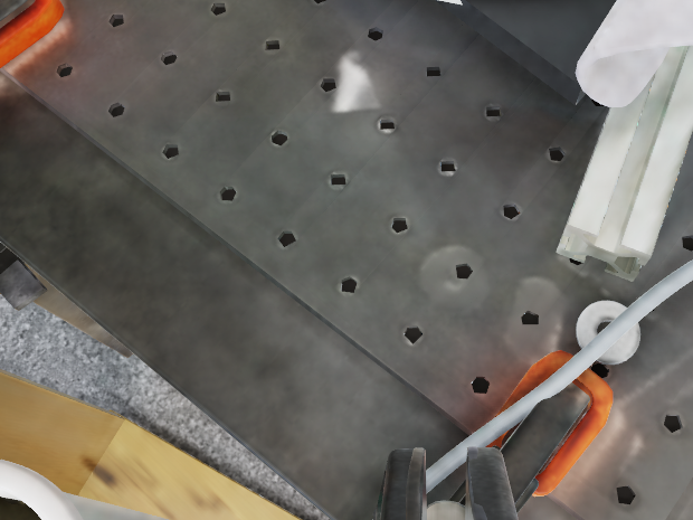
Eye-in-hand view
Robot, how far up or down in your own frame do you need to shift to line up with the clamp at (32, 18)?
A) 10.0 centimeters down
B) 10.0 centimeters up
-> B)
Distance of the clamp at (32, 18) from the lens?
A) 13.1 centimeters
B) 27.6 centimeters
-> B)
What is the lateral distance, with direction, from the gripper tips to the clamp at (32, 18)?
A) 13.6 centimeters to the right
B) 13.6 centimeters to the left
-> B)
